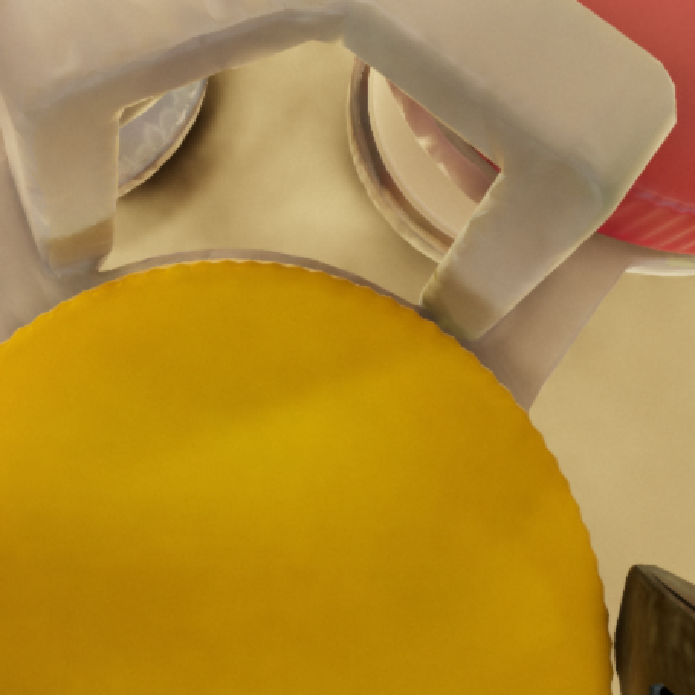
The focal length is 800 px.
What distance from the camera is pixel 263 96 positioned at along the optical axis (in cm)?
19.4

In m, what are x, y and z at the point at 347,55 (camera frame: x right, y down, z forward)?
(0.000, -0.076, 0.199)

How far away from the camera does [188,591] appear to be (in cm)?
9.7

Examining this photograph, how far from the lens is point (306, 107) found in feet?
0.643

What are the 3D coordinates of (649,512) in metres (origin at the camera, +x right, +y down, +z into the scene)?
(0.068, 0.035, 0.205)

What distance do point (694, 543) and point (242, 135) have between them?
0.466ft

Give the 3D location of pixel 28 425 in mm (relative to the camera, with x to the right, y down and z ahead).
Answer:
(-39, 9, 95)

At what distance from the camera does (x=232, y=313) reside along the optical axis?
100mm

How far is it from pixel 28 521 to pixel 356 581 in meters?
0.039

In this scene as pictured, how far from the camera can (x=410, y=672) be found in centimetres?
10.1

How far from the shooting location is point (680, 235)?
12.2 cm

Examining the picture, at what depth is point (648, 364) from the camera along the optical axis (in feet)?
0.681

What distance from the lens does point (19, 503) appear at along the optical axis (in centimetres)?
9.4

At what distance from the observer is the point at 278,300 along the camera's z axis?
0.101 m
